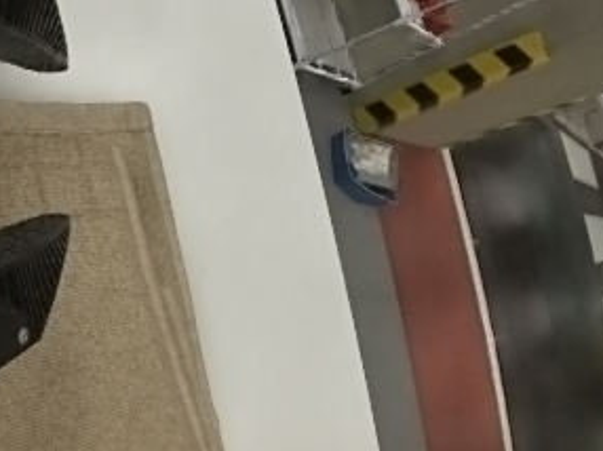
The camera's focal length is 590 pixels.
the container at (391,188) depth value	214 cm
point-to-point distance the rack at (304,26)–the container at (391,188)	66 cm
the rack at (304,26) depth from viewpoint	206 cm
the blue bin at (346,184) / the surface at (232,76) distance	160 cm
the blue bin at (346,184) depth estimate	206 cm
